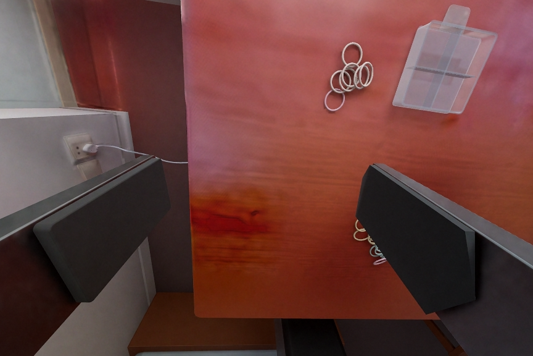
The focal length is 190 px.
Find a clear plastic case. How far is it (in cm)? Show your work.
Location: (464, 54)
Edges: (410, 47), (478, 78)
Size in the image = sqrt((478 - 410)^2 + (78 - 47)^2) = 75 px
True size ≈ 7.1 cm
Distance from the camera = focal length * true size / size in the image = 190 * 7.1 / 75 = 18.0 cm
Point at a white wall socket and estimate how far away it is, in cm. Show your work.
Location: (83, 141)
Edges: (68, 148), (92, 142)
Size in the image = sqrt((92 - 68)^2 + (148 - 142)^2) = 25 px
True size ≈ 7.7 cm
Distance from the camera = focal length * true size / size in the image = 190 * 7.7 / 25 = 58.5 cm
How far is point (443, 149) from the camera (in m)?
0.21
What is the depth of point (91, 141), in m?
0.65
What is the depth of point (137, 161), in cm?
6.5
